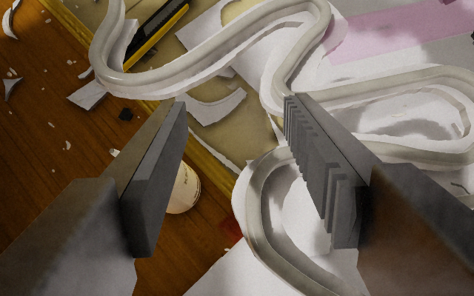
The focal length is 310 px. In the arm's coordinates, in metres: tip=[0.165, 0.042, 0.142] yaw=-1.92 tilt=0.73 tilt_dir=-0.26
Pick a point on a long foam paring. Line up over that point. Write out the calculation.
Long foam paring: at (218, 155)
Spot straight below the gripper: (255, 206)
Error right in the picture ≈ -0.036 m
Error up in the picture ≈ 0.056 m
Picture right, in the arm's axes = (cos(yaw), sin(yaw)) = (cos(-1.92), sin(-1.92)) = (-0.342, -0.940)
Picture up, in the arm's axes = (-sin(yaw), cos(yaw)) = (0.940, -0.342)
Move = error right × picture right + error up × picture up = -0.036 × (-0.342, -0.940) + 0.056 × (0.940, -0.342) = (0.065, 0.015) m
Goal = tip + move = (0.165, 0.042) + (0.065, 0.015) = (0.230, 0.057) m
Distance to move = √(0.065² + 0.015²) = 0.067 m
Lined up before moving (within 0.02 m)? 0.067 ≥ 0.02, so no
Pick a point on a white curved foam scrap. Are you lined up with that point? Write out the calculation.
White curved foam scrap: at (214, 109)
Spot straight below the gripper: (255, 206)
Error right in the picture ≈ -0.040 m
Error up in the picture ≈ 0.112 m
Picture right, in the arm's axes = (cos(yaw), sin(yaw)) = (cos(-1.92), sin(-1.92)) = (-0.342, -0.940)
Picture up, in the arm's axes = (-sin(yaw), cos(yaw)) = (0.940, -0.342)
Move = error right × picture right + error up × picture up = -0.040 × (-0.342, -0.940) + 0.112 × (0.940, -0.342) = (0.119, -0.001) m
Goal = tip + move = (0.165, 0.042) + (0.119, -0.001) = (0.284, 0.041) m
Distance to move = √(0.119² + (-0.001)²) = 0.119 m
Lined up (within 0.02 m)? 0.119 ≥ 0.02, so no
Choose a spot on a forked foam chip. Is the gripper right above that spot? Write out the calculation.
Forked foam chip: at (8, 85)
Spot straight below the gripper: (255, 206)
Error right in the picture ≈ -0.299 m
Error up in the picture ≈ 0.166 m
Picture right, in the arm's axes = (cos(yaw), sin(yaw)) = (cos(-1.92), sin(-1.92)) = (-0.342, -0.940)
Picture up, in the arm's axes = (-sin(yaw), cos(yaw)) = (0.940, -0.342)
Move = error right × picture right + error up × picture up = -0.299 × (-0.342, -0.940) + 0.166 × (0.940, -0.342) = (0.258, 0.224) m
Goal = tip + move = (0.165, 0.042) + (0.258, 0.224) = (0.423, 0.266) m
Distance to move = √(0.258² + 0.224²) = 0.342 m
Lined up (within 0.02 m)? 0.342 ≥ 0.02, so no
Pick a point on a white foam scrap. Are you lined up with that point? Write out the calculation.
White foam scrap: at (87, 92)
Spot straight below the gripper: (255, 206)
Error right in the picture ≈ -0.193 m
Error up in the picture ≈ 0.146 m
Picture right, in the arm's axes = (cos(yaw), sin(yaw)) = (cos(-1.92), sin(-1.92)) = (-0.342, -0.940)
Picture up, in the arm's axes = (-sin(yaw), cos(yaw)) = (0.940, -0.342)
Move = error right × picture right + error up × picture up = -0.193 × (-0.342, -0.940) + 0.146 × (0.940, -0.342) = (0.203, 0.131) m
Goal = tip + move = (0.165, 0.042) + (0.203, 0.131) = (0.368, 0.173) m
Distance to move = √(0.203² + 0.131²) = 0.242 m
Lined up (within 0.02 m)? 0.242 ≥ 0.02, so no
